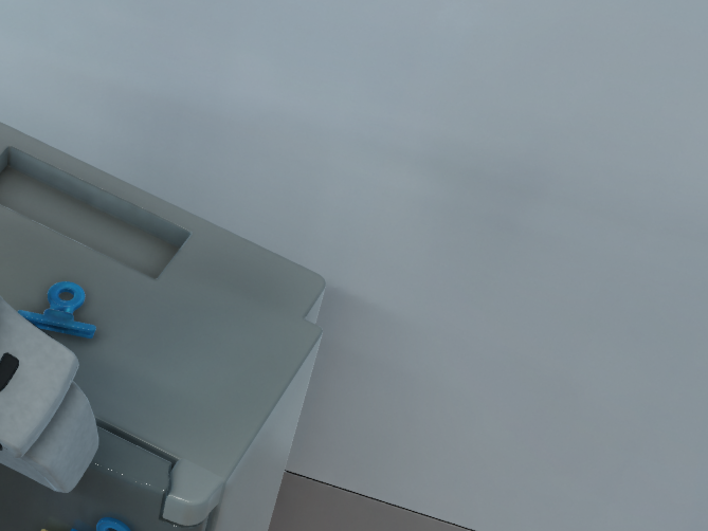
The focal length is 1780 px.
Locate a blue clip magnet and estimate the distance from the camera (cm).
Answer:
(57, 316), 115.4 cm

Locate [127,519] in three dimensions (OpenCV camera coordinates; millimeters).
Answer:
(-143, 160, 1120)

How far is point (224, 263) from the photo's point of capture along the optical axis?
1223mm

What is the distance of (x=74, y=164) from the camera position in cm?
125.8

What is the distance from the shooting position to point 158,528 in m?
1.116

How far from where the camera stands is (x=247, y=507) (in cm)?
123.1

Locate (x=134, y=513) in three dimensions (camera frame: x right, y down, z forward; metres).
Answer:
(-0.137, 0.155, 1.112)

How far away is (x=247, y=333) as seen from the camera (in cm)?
118.6

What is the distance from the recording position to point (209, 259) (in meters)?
1.223

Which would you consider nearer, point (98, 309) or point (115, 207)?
point (98, 309)

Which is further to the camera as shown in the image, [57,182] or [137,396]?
[57,182]

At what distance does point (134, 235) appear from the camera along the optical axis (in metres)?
1.252

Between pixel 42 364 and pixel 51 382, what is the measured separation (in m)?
0.011

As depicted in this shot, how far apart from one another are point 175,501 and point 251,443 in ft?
0.222

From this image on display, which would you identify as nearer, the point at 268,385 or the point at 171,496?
the point at 171,496

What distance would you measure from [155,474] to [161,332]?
0.115 m

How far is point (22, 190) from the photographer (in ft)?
4.133

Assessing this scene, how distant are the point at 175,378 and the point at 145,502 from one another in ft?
0.295
